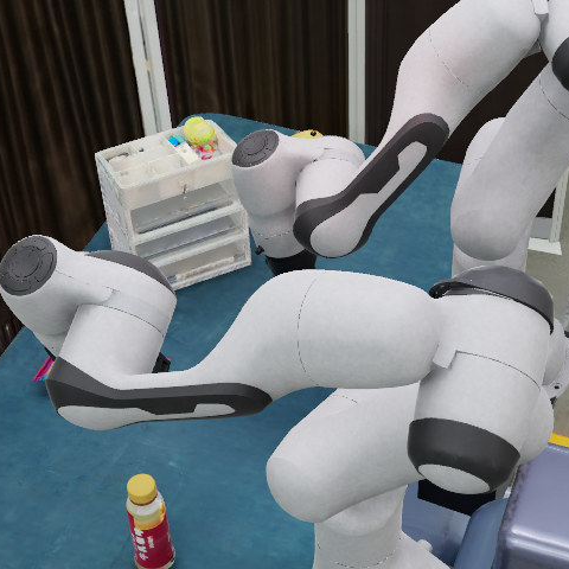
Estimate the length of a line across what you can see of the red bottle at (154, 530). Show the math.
Physical size ≈ 5.2 cm
Endpoints: (131, 536), (169, 527)
Size in pixels = √((169 − 131)² + (536 − 527)²) = 39 px
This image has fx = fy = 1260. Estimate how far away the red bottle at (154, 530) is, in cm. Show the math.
Depth = focal length × physical size ÷ size in pixels = 1260 × 5.2 ÷ 39 = 168.0 cm
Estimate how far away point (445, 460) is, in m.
1.110
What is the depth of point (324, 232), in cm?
161.8
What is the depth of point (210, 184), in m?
2.057
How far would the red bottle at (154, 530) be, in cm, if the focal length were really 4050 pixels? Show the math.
Depth = focal length × physical size ÷ size in pixels = 4050 × 5.2 ÷ 39 = 540.0 cm
